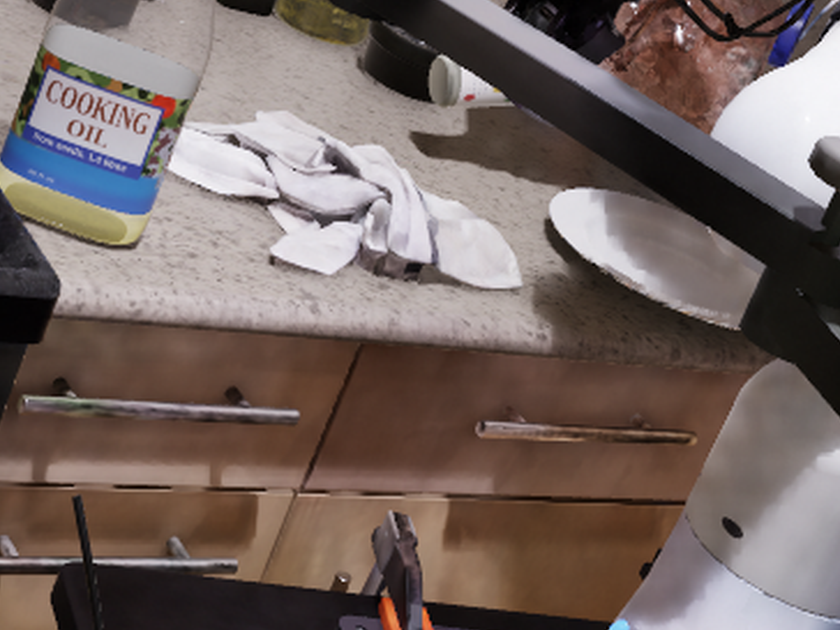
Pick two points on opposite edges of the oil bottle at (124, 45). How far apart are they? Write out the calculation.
True size ≈ 10.1 cm
Edges: (48, 18), (202, 74)
Size in pixels = sqrt((202 - 48)^2 + (74 - 18)^2) = 164 px
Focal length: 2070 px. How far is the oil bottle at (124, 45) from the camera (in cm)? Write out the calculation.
Distance from the camera = focal length * true size / size in pixels = 2070 * 10.1 / 164 = 127.5 cm
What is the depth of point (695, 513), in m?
1.038
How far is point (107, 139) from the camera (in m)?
1.296
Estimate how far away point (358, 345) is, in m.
1.440
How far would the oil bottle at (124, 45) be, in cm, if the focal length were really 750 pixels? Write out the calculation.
Distance from the camera = focal length * true size / size in pixels = 750 * 10.1 / 164 = 46.2 cm
